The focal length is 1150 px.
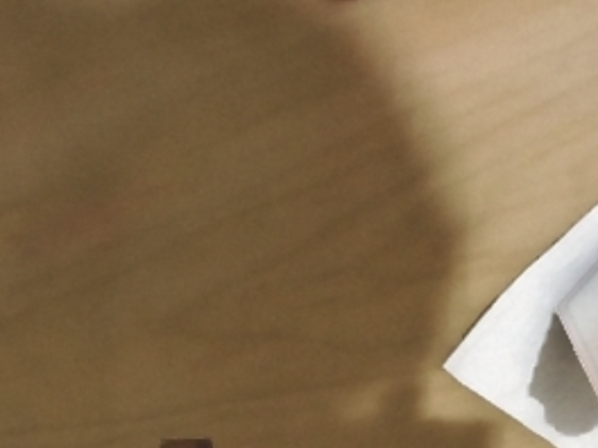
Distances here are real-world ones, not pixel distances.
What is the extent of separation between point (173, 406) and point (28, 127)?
87mm

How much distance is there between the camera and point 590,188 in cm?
29.3

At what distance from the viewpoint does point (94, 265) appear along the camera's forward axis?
296 millimetres

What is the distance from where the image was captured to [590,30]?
0.28m

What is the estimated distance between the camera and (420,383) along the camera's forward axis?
1.035 feet

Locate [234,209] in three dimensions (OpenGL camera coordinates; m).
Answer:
(-0.016, 0.004, -0.291)

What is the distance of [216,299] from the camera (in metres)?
0.30

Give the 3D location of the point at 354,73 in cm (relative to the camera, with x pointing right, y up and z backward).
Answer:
(1.3, 3.5, -27.7)

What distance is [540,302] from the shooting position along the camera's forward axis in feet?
0.99

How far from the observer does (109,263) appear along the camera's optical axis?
0.30m

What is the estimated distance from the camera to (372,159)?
0.941 ft

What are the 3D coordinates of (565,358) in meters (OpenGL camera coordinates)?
(0.071, -0.036, -0.310)

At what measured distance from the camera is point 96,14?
269 millimetres
